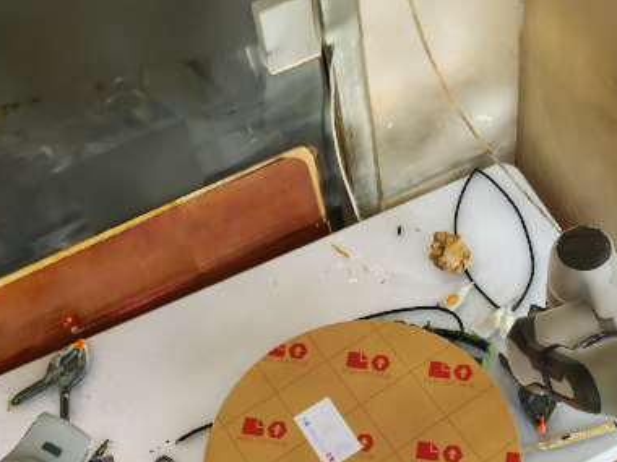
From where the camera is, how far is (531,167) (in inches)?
81.41

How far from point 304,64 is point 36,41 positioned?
1.488 feet

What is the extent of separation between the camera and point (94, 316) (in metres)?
1.943

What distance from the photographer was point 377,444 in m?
1.645

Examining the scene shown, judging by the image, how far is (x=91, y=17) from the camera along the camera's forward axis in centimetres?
149.5

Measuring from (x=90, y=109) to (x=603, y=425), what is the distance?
942mm

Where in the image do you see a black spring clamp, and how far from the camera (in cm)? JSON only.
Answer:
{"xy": [77, 373], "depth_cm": 184.2}

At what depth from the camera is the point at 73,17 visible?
4.861 feet

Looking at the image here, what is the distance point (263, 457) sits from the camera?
1.657 meters

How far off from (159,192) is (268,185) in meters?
0.198

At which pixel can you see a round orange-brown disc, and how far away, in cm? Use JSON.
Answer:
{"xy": [309, 461], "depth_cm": 164.5}

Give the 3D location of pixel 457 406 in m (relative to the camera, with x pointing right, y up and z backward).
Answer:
(0.233, -0.274, -1.664)

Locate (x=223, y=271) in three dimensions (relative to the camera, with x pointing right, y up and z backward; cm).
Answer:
(-15.7, -7.5, -200.8)

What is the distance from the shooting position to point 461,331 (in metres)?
1.775

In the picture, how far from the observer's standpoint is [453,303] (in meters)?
1.841

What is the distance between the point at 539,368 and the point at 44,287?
3.089 ft
